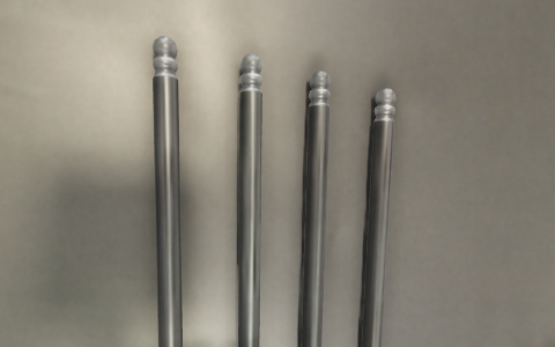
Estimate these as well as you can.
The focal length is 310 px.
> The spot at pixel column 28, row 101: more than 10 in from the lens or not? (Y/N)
N
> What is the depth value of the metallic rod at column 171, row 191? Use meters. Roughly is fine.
Around 0.12 m.
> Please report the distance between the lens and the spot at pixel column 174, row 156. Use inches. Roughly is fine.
Looks like 5 in.
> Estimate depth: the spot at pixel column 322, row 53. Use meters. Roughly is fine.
0.15 m.
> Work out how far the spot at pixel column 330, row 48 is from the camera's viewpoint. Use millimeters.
Depth: 148 mm.
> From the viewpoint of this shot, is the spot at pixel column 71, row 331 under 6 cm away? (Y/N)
N
